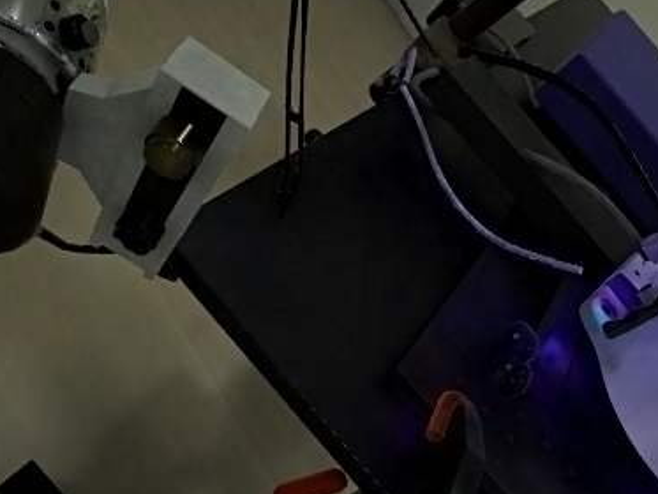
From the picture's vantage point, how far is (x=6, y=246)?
25.0cm

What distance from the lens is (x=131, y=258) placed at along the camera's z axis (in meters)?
0.329

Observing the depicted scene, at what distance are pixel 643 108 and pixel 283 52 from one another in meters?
1.344

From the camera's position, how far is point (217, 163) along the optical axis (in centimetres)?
25.6

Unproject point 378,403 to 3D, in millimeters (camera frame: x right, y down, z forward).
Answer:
(29, 93, 405)

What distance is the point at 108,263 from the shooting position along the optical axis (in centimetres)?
123.5

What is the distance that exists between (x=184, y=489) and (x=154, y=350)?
0.247 metres

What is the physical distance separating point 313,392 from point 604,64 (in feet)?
1.692

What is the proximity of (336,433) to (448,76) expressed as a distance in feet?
1.010

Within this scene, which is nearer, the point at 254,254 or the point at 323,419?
the point at 323,419

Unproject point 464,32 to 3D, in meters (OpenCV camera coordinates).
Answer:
(0.135, -0.213, 0.702)

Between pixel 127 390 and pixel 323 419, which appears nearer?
pixel 323 419

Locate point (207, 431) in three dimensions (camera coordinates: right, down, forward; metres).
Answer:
(-0.214, 0.322, 1.179)

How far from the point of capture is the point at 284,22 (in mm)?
2006

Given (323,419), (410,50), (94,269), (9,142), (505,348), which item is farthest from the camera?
(94,269)

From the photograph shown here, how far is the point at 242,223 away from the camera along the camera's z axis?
0.417 metres

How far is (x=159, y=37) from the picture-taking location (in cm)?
164.1

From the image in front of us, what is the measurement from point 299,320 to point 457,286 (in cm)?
14.4

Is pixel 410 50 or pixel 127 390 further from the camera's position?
pixel 127 390

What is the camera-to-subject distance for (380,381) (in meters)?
0.415

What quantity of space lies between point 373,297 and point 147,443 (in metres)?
0.783

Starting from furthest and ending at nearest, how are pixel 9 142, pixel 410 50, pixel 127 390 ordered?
1. pixel 127 390
2. pixel 410 50
3. pixel 9 142

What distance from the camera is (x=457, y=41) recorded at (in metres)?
0.703
